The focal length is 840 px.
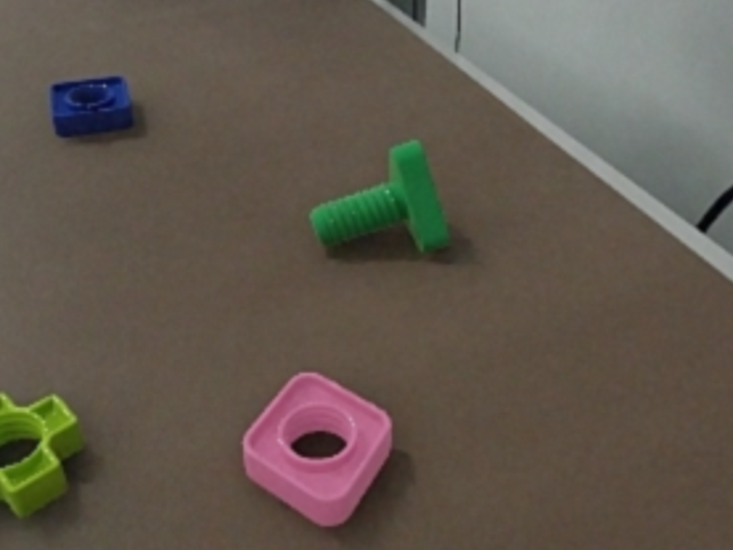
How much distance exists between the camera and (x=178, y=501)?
0.938 feet

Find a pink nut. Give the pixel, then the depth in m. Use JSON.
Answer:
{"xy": [316, 487], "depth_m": 0.278}

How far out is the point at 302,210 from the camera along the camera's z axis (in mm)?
420

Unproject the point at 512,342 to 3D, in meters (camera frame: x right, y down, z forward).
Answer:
(0.060, 0.027, 0.348)

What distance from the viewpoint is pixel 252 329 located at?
351mm

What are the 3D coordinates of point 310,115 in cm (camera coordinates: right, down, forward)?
(-3.3, -9.6, 49.8)

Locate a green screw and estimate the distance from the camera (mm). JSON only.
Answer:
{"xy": [369, 215], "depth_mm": 385}

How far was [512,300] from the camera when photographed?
368mm

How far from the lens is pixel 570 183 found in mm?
442

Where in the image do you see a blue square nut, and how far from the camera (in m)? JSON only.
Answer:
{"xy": [109, 115], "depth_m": 0.469}

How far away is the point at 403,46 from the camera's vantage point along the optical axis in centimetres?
57.7

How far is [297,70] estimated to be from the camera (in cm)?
54.5

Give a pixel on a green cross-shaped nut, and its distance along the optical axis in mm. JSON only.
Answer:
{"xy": [19, 485], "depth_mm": 272}

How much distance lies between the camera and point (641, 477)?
11.64 inches
